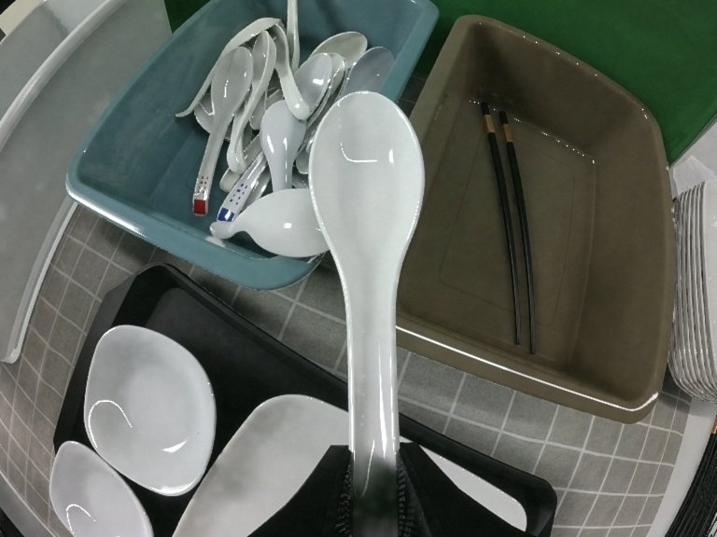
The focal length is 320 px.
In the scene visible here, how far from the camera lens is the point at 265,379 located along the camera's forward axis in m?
0.23

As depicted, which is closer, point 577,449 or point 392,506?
point 392,506

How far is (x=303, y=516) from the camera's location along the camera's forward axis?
4.6 cm

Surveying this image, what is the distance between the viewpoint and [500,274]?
248 mm

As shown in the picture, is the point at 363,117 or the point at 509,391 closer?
the point at 363,117

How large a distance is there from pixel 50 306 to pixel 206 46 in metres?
0.32

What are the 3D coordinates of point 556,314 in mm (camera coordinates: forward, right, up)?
(240, 169, -39)

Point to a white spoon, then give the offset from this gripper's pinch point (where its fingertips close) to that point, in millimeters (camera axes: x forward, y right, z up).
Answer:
[364, 136], offset (36, -2, 109)

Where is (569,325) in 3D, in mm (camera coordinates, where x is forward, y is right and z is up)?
(237, 183, -50)

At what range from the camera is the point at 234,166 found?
227 millimetres

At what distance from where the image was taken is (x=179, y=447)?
0.665 feet

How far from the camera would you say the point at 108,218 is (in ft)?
0.54

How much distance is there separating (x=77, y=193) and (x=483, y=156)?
0.34 meters

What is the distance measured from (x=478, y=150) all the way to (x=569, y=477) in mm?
318

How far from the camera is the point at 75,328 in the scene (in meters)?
0.23

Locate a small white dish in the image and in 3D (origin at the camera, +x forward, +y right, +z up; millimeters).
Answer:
[149, 423], at (207, -171, -128)

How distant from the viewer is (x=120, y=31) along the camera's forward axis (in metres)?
0.20

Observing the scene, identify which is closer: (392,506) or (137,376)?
(392,506)

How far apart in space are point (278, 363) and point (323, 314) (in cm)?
5.0
